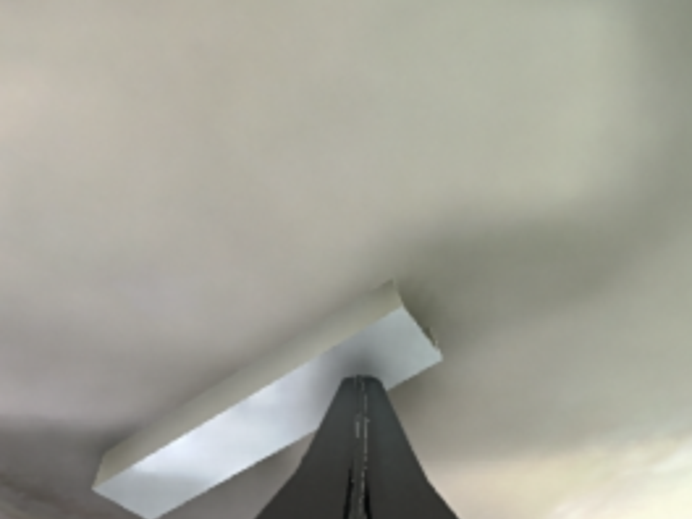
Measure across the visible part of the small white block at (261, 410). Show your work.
Real size ≈ 1.9 cm
Opposite edges: (238, 371), (284, 447)
Size in the image = sqrt((284 - 238)^2 + (447 - 371)^2) = 89 px
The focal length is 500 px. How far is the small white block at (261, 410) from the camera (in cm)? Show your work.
Depth = focal length * real size / size in the image = 500 * 1.9 / 89 = 10.7 cm
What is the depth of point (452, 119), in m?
0.081
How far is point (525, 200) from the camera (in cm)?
9.0
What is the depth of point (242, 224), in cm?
8.6
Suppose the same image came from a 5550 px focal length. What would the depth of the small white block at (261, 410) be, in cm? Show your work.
Depth = focal length * real size / size in the image = 5550 * 1.9 / 89 = 118.5 cm
